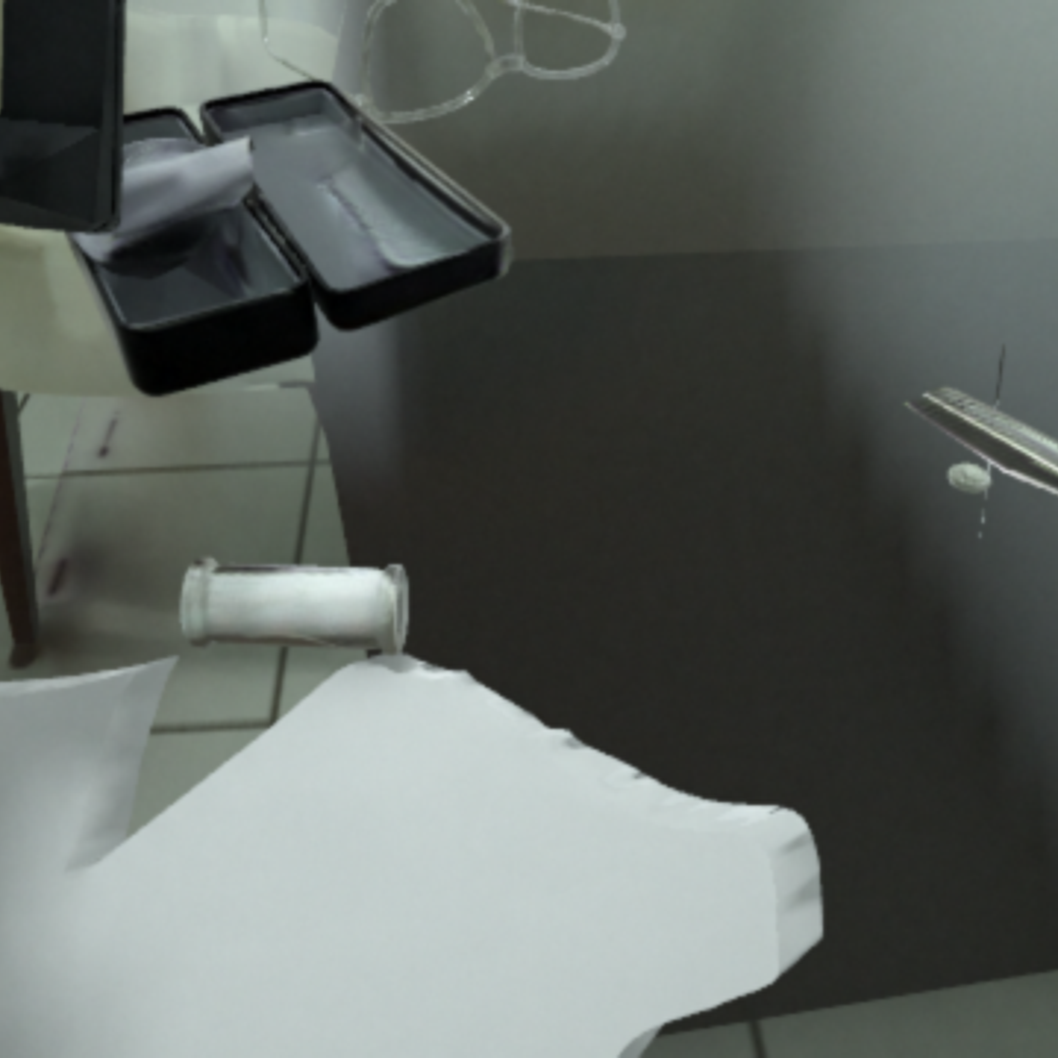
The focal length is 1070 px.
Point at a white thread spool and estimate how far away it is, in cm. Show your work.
Position in the image: (207, 621)
Opposite edges: (179, 603), (408, 610)
Apparent size = √((408 - 179)² + (610 - 603)²) = 229 px
True size ≈ 5.3 cm
Distance from the camera = focal length × true size / apparent size = 1070 × 5.3 / 229 = 24.8 cm
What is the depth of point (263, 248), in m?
0.373
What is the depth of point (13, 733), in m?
0.231
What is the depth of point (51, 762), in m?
0.225
